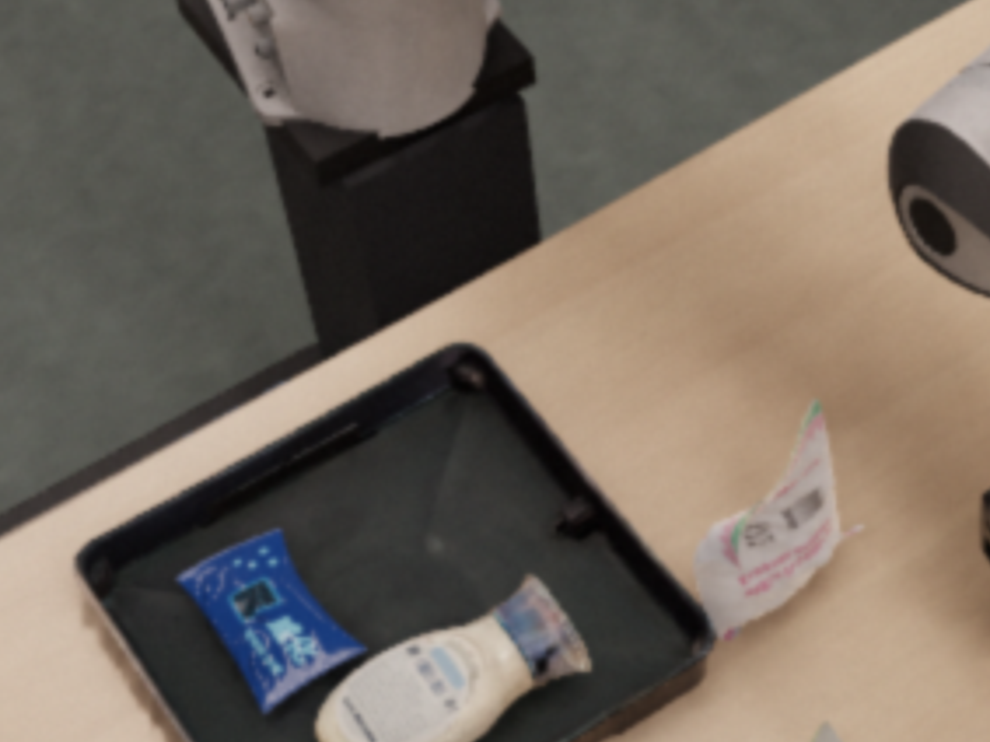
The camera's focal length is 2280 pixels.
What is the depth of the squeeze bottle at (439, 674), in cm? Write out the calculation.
Actual size ≈ 6.7 cm
Opposite edges: (417, 637), (478, 738)
Apparent size = √((478 − 417)² + (738 − 637)²) = 118 px
Distance = focal length × actual size ÷ apparent size = 2280 × 6.7 ÷ 118 = 129.5 cm
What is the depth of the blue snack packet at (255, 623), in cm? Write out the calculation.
Actual size ≈ 5.7 cm
Opposite edges: (224, 644), (307, 589)
Apparent size = √((307 − 224)² + (644 − 589)²) = 100 px
Distance = focal length × actual size ÷ apparent size = 2280 × 5.7 ÷ 100 = 130.0 cm
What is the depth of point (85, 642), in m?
1.323
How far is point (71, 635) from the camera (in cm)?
132.5
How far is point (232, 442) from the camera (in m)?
1.405
